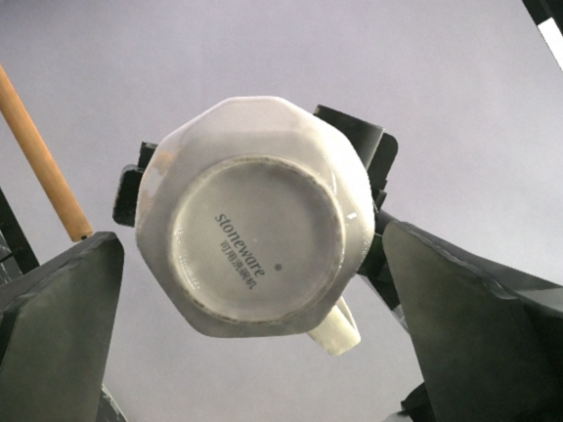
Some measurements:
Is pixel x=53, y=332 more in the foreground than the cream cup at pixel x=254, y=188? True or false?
true
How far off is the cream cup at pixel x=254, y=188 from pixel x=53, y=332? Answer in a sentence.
Going straight from pixel x=53, y=332 to the cream cup at pixel x=254, y=188 covers 58 millimetres.
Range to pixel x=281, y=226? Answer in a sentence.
From the lens, pixel x=281, y=226 is about 127 millimetres away.
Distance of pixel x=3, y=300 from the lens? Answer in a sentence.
Looking through the camera, pixel x=3, y=300 is about 89 millimetres away.
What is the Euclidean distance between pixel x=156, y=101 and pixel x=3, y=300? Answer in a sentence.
Going straight from pixel x=156, y=101 to pixel x=3, y=300 covers 752 millimetres.
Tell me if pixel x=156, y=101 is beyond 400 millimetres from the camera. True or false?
true
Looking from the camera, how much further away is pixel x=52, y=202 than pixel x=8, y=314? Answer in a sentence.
The depth gap between pixel x=8, y=314 and the farther pixel x=52, y=202 is 300 millimetres.
